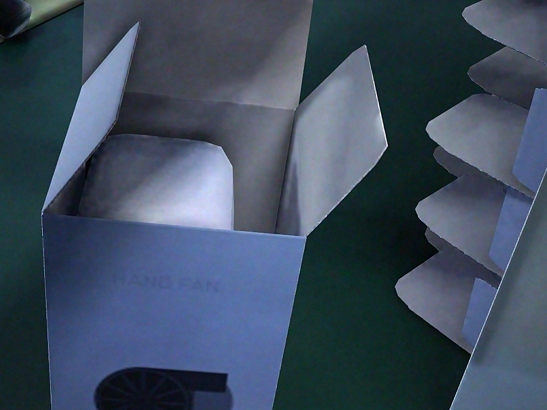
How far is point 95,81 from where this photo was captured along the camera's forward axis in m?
0.245

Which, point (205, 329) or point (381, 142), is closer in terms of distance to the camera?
point (381, 142)

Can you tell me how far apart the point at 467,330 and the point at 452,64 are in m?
0.328

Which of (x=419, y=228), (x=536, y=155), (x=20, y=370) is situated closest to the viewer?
(x=536, y=155)

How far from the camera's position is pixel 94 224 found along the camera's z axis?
213 mm

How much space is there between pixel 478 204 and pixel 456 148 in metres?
0.074

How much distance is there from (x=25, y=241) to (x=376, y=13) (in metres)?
0.424

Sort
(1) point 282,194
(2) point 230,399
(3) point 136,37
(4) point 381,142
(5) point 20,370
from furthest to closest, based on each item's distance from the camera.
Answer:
1. (5) point 20,370
2. (1) point 282,194
3. (2) point 230,399
4. (3) point 136,37
5. (4) point 381,142

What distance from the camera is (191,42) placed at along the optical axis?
255 millimetres

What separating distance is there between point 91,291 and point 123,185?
0.030 meters

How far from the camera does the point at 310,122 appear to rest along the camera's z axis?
25.0 centimetres

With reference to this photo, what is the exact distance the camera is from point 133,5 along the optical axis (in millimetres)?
250

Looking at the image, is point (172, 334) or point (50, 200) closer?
point (50, 200)

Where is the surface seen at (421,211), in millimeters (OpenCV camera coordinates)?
(77, 3, 438)

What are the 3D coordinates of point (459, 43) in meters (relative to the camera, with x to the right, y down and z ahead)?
(0.163, -0.142, 0.740)

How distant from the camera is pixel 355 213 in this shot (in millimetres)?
529

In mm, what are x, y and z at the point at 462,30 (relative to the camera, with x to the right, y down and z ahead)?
(171, -158, 763)

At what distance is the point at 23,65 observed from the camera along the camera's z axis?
617mm

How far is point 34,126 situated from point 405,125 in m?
0.262

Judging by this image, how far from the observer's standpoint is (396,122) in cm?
62.2

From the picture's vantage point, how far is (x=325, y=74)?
26.18 inches

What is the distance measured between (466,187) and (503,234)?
69 millimetres

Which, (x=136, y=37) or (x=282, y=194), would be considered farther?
(x=282, y=194)
